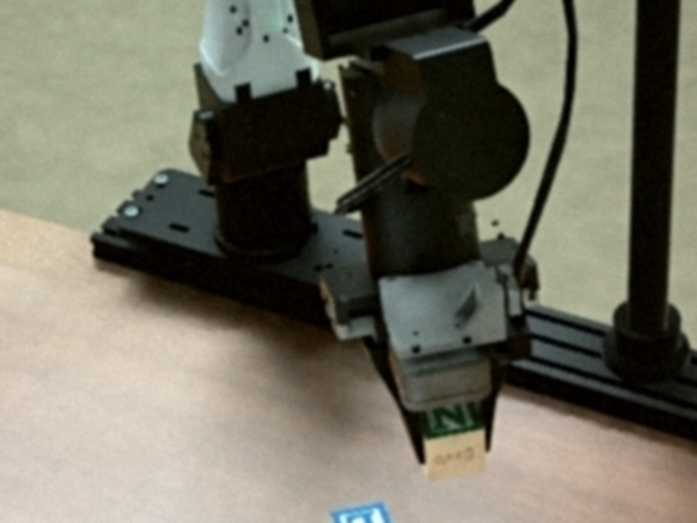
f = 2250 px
Point (194, 88) sits 3.04 m from the camera.
Point (160, 516) lies at roughly 1.34 m from the camera.
Point (201, 132) sits 1.39 m from the camera.
Measured from the camera, point (599, 206) is 2.79 m away.
In camera coordinates, point (566, 478) has a depth of 1.35 m.
Of point (662, 339) and point (543, 186), the one sitting further away is point (662, 339).
